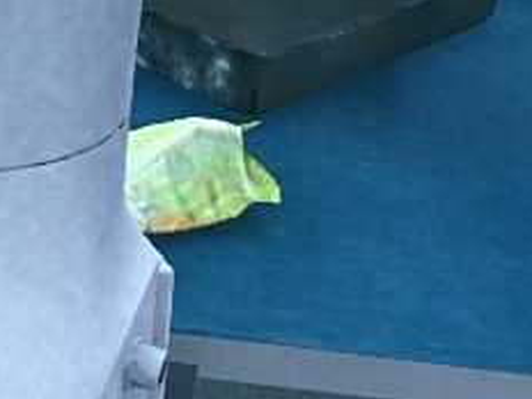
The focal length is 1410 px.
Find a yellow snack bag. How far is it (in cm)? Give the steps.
Pixel: (180, 177)
Opposite edges: (187, 119), (208, 224)
Span in pixels = √((208 - 187)² + (224 - 119)²) = 107 px
Physical span ≈ 5.1 cm
Depth = focal length × physical span / span in pixels = 1410 × 5.1 / 107 = 67.2 cm
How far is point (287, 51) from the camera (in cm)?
77.6
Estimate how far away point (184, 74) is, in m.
0.799
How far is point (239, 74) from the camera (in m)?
0.774
